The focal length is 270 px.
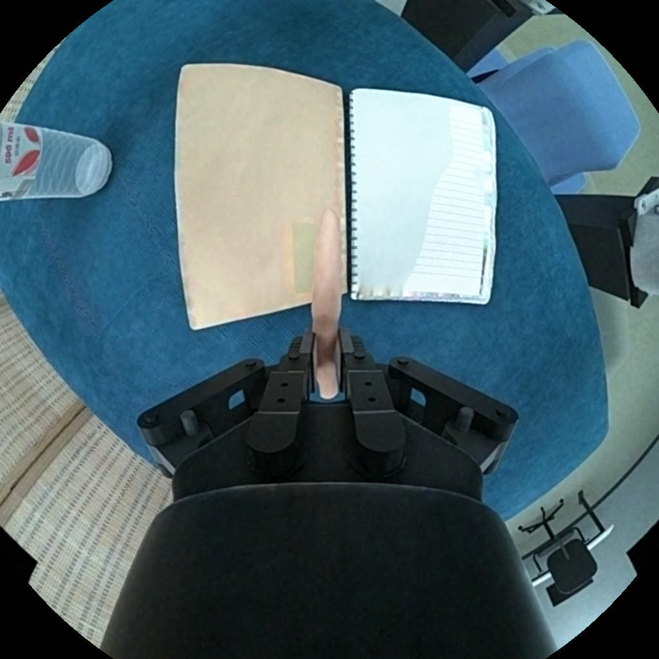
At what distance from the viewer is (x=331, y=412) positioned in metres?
0.083

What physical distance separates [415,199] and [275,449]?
0.239 metres

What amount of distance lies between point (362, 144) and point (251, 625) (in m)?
0.271

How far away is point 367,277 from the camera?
248 mm

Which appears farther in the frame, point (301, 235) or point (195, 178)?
point (301, 235)

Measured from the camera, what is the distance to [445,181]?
0.704 feet

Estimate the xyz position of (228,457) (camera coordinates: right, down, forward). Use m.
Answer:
(-0.027, 0.034, 0.063)

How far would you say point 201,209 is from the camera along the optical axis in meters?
0.157

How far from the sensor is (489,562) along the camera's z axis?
0.062ft

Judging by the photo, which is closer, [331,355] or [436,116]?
[331,355]

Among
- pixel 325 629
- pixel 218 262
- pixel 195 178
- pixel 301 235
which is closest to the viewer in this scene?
pixel 325 629

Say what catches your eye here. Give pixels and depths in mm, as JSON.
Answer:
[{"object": "clear water bottle", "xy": [73, 170], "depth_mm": 143}, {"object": "spiral notebook", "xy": [251, 165], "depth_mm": 166}]

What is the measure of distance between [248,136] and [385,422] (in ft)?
0.662

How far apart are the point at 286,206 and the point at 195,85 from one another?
12.3 cm

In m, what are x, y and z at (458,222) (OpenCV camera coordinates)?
(0.125, -0.104, 0.229)

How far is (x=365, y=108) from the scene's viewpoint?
0.189 meters

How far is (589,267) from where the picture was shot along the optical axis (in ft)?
1.104

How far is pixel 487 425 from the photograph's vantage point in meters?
0.073
